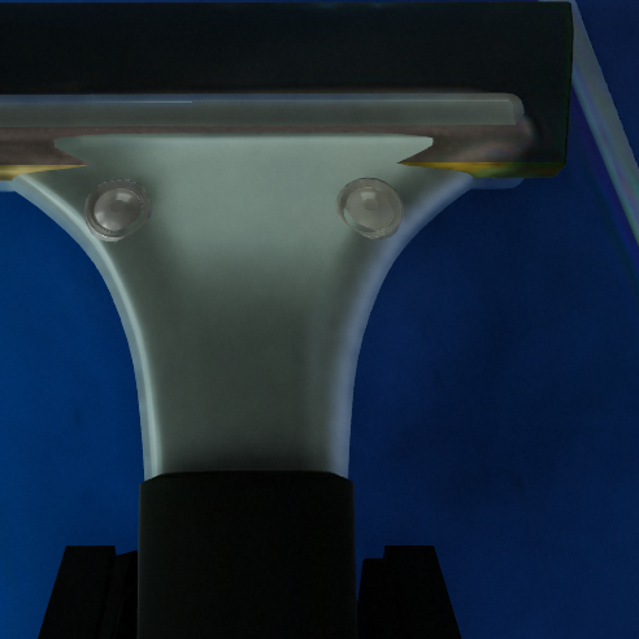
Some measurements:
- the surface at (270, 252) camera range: 9.5 centimeters
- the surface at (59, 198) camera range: 10.0 centimeters
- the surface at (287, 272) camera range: 9.4 centimeters
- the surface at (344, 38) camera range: 12.4 centimeters
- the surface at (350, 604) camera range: 8.1 centimeters
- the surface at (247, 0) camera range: 15.9 centimeters
